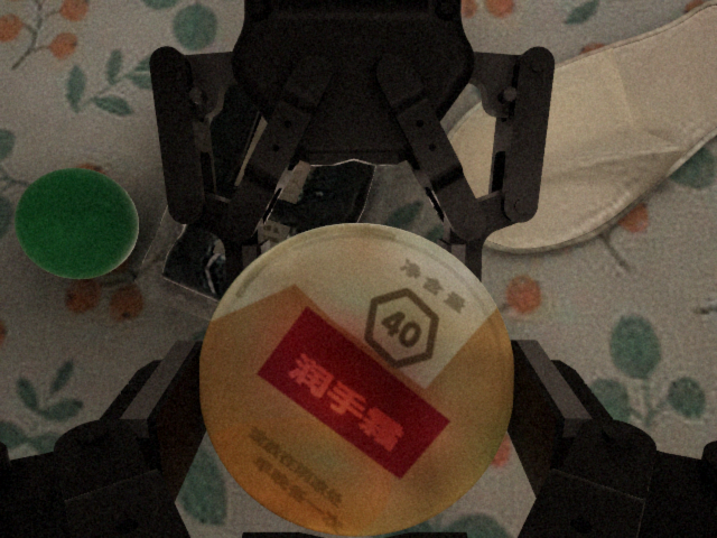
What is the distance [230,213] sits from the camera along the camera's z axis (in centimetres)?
19.2

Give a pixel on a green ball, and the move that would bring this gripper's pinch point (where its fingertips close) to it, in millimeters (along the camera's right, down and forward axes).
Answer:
(101, 222), offset (-133, -50, 145)

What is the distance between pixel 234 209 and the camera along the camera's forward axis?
19.2 cm

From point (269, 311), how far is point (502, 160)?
0.123 meters

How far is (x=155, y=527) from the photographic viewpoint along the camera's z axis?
6.8 centimetres

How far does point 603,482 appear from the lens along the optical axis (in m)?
0.083

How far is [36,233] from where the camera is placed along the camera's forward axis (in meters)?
0.279

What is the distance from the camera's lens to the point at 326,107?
7.41 inches

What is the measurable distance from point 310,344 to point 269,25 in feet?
0.376

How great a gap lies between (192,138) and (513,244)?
0.699 ft

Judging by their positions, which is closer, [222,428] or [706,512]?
[706,512]

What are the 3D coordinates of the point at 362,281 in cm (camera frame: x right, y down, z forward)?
(0.1, 0.3, 12.8)

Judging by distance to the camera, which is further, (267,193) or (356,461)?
(267,193)

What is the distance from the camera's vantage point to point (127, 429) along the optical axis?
0.315ft

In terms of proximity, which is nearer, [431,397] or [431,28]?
[431,397]

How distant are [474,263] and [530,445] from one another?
0.095m

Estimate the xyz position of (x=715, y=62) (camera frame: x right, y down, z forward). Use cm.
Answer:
(23.8, -13.8, 36.7)

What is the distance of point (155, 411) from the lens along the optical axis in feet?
0.338
